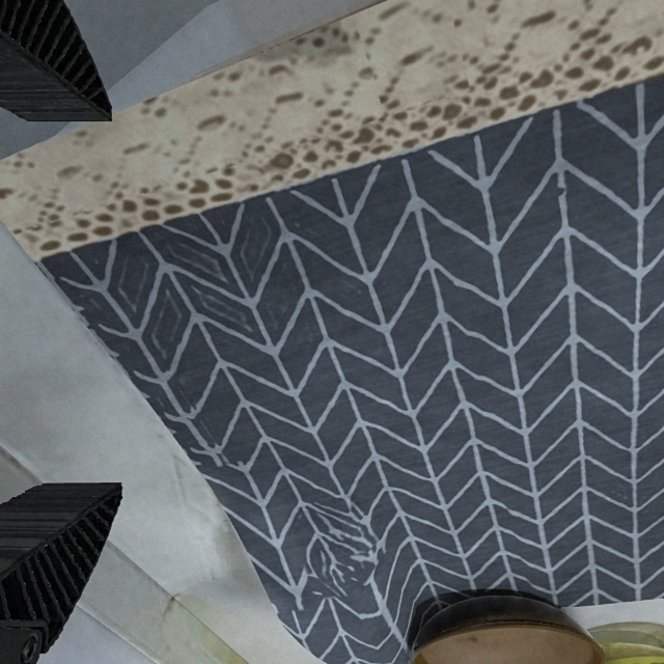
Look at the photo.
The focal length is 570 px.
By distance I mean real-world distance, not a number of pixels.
Straight-line distance, pixel 231,408 to pixel 593,517: 23.2 centimetres.
In camera coordinates, pixel 391,137 has a depth of 20.9 centimetres.
Of the two, pixel 593,517 and pixel 301,110, the one nearest the camera is pixel 301,110.
Seen from the camera, pixel 663,555 lies at a depth of 37.3 centimetres.
Pixel 3,615 has a depth from the camera of 11.7 centimetres.
